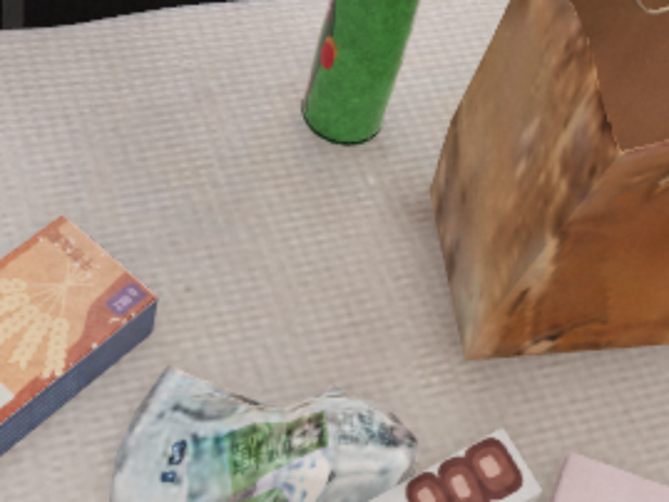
The point at [46, 316] — depth?
A: 172.9 centimeters
B: 89.0 centimeters
B: 89.0 centimeters
The green chips can at [379, 6] — depth?
A: 195.8 centimeters
B: 96.4 centimeters
C: 47.5 centimeters
B: 96.4 centimeters
The light blue crumpled packet at [294, 451] — depth?
A: 87.8 centimeters
B: 297.8 centimeters
C: 131.9 centimeters
D: 198.2 centimeters
A: 87.8 centimeters
The point at [292, 448] — depth?
A: 175.4 centimeters
B: 87.9 centimeters
B: 87.9 centimeters
The point at [513, 165] — depth?
A: 91.5 centimeters
B: 171.6 centimeters
A: 91.5 centimeters
The point at [555, 301] — depth?
A: 305.2 centimeters
B: 169.5 centimeters
C: 94.1 centimeters
C: 94.1 centimeters
